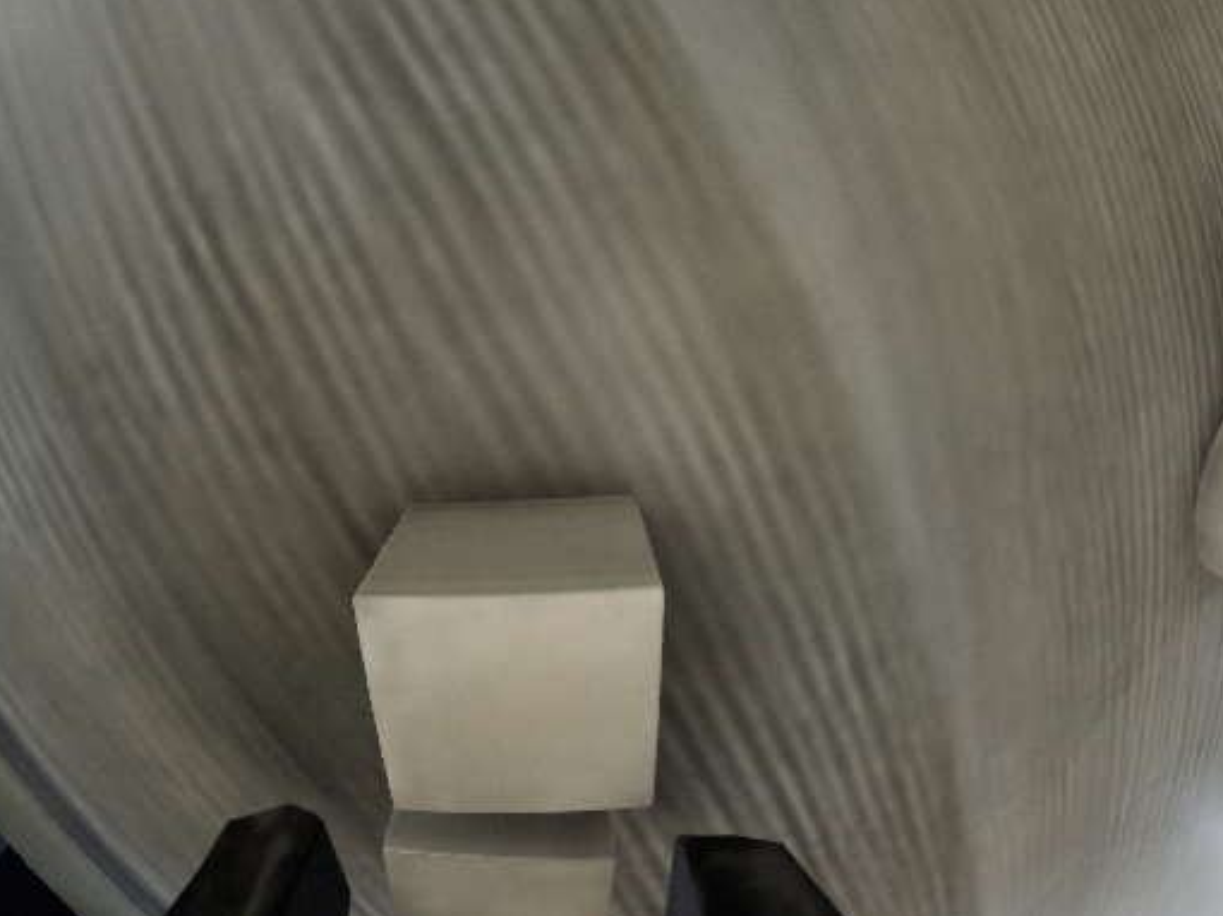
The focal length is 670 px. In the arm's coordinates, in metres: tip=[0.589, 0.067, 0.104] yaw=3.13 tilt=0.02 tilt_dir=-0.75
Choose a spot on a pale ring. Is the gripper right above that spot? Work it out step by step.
Pale ring: pixel (1221, 521)
Where the gripper would land: (508, 790)
Offset right in the picture ≈ 0.135 m
Offset up in the picture ≈ 0.047 m
Picture right, in the arm's axes = (cos(yaw), sin(yaw)) = (cos(3.13), sin(3.13)) = (-1.000, 0.012)
Picture up, in the arm's axes = (-sin(yaw), cos(yaw)) = (-0.012, -1.000)
Move = offset right × picture right + offset up × picture up = 0.135 × (-1.000, 0.012) + 0.047 × (-0.012, -1.000) = (-0.136, -0.045) m
Target = tip + move = (0.589, 0.067) + (-0.136, -0.045) = (0.453, 0.022) m
Distance to move = √((-0.136)² + (-0.045)²) = 0.143 m
Lined up (within 0.02 m)? 0.143 ≥ 0.02, so no
